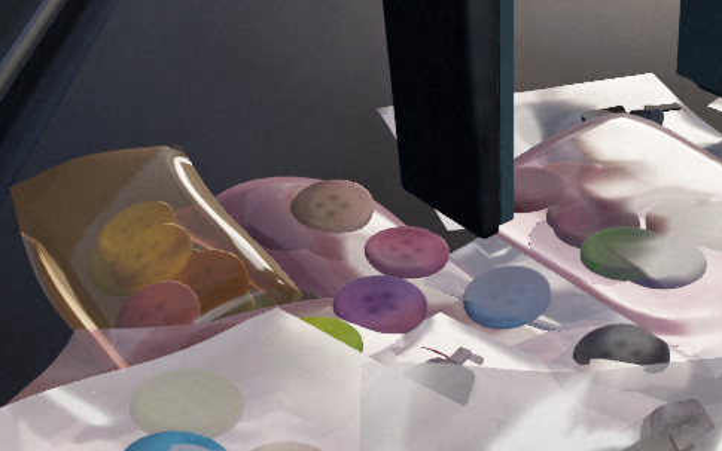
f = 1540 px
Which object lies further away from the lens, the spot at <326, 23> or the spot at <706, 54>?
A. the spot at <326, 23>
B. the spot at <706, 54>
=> A
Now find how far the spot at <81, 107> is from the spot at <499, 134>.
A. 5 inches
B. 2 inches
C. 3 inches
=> A
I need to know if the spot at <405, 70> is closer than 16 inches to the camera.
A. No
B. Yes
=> B
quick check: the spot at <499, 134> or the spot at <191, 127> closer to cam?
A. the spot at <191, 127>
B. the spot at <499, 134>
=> B
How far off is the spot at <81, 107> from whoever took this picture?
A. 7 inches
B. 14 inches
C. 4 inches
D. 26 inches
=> B
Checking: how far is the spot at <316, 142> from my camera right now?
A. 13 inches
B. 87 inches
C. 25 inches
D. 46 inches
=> A
